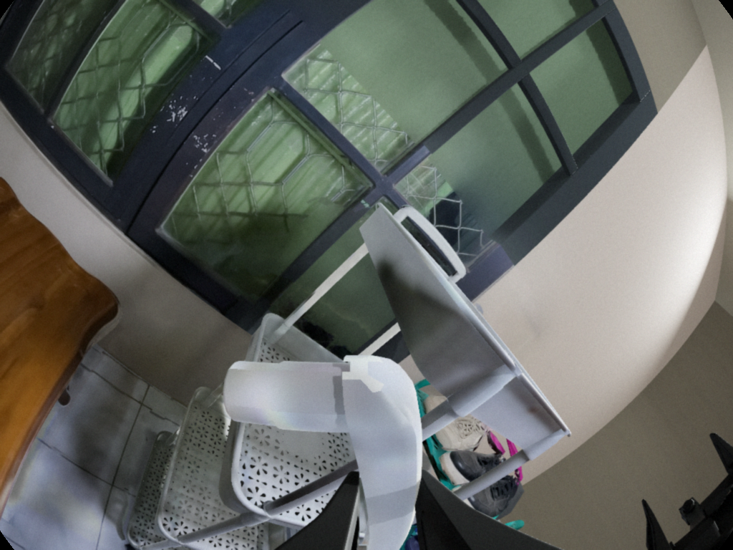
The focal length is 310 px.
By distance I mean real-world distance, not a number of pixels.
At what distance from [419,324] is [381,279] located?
0.100 metres

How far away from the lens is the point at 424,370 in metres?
0.200

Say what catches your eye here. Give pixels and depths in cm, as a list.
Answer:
- white plastic storage cart [426, 301]: 23.6 cm
- white plastic handle [371, 394]: 6.1 cm

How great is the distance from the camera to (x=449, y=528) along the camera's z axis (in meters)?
0.049

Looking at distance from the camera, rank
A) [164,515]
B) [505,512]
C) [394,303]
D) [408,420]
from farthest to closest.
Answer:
[505,512], [164,515], [394,303], [408,420]

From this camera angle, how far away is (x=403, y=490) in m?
0.075

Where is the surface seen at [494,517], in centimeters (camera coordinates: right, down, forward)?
(32.3, 60.9, 55.8)

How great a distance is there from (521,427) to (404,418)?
0.254 metres

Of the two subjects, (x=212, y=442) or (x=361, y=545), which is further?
(x=212, y=442)

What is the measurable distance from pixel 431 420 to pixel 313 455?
32.3cm

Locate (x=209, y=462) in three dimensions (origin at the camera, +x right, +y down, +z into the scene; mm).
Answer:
(-342, 409, 523)

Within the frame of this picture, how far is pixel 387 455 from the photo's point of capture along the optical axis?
0.217 ft

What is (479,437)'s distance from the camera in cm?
77.3

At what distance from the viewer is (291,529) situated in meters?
0.727

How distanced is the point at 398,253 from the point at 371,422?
0.273 metres

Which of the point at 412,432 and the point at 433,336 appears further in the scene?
the point at 433,336

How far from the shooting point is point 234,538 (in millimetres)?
416

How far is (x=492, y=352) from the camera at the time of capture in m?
0.184
